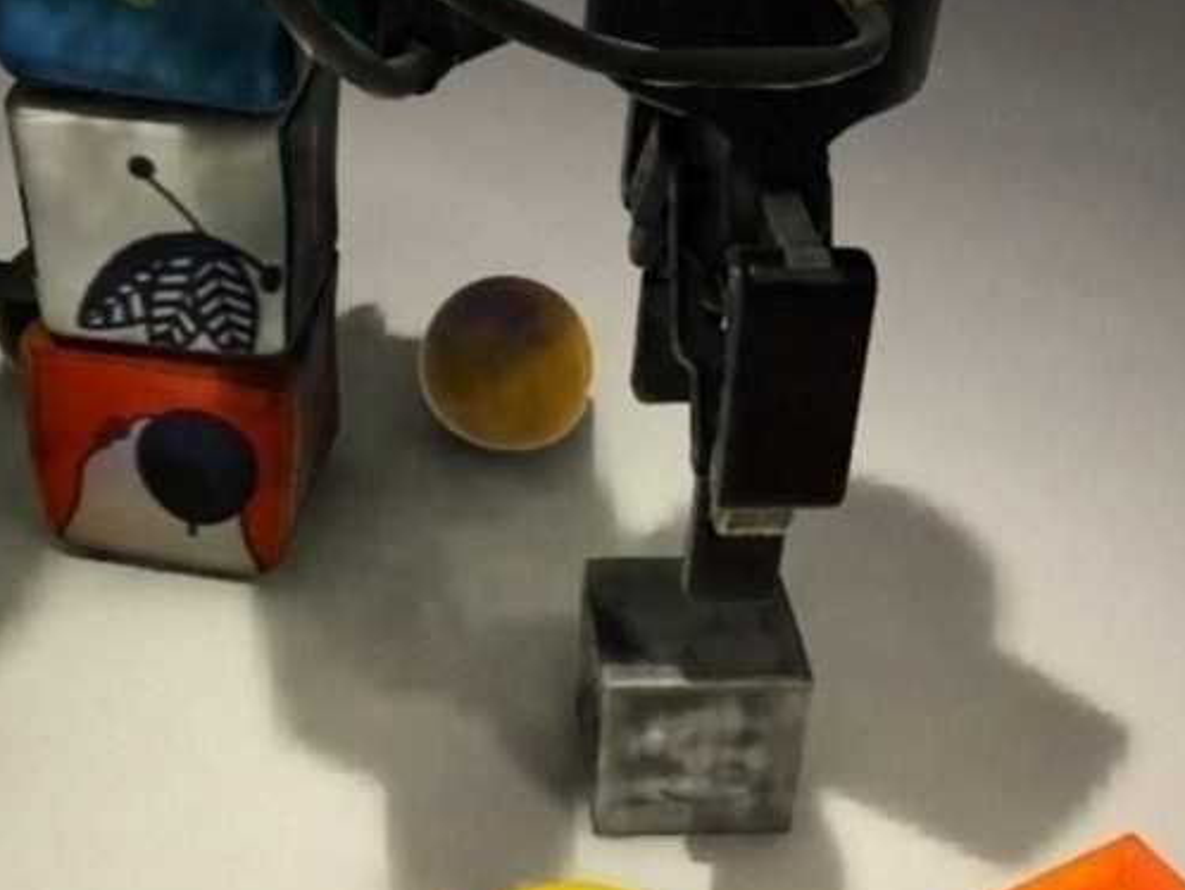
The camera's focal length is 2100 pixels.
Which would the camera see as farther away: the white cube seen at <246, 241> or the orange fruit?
The orange fruit.
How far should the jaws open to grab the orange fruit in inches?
Approximately 2.3 in.
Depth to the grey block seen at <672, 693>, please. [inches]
Approximately 21.3 in.
